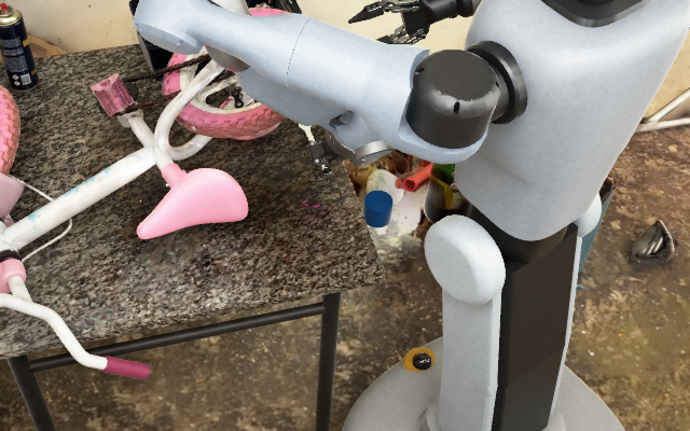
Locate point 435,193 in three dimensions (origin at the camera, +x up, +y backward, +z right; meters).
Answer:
(0.059, -2.481, 0.239)

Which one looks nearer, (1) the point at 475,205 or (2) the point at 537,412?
(1) the point at 475,205

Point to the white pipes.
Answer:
(673, 123)

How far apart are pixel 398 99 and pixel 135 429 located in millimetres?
1366

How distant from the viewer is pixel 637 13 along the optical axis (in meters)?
1.093

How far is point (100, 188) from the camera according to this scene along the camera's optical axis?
146.2 centimetres

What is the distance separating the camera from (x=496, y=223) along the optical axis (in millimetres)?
1353

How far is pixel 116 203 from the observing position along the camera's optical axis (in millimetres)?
1610

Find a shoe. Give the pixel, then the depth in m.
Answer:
[656, 244], 2.535 m

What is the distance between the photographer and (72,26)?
6.840 ft

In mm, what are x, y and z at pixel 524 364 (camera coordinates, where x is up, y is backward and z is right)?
(-252, -1573, 303)

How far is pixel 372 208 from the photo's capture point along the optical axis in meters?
2.517

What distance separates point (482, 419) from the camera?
5.342 feet

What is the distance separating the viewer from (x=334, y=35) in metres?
1.082

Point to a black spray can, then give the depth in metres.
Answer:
[22, 52], 1.703 metres

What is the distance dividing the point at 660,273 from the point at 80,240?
5.301ft

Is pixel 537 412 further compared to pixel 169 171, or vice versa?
pixel 537 412

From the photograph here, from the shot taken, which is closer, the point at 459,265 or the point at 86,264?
the point at 459,265

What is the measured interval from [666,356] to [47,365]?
5.007 feet

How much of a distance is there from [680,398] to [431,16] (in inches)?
49.69
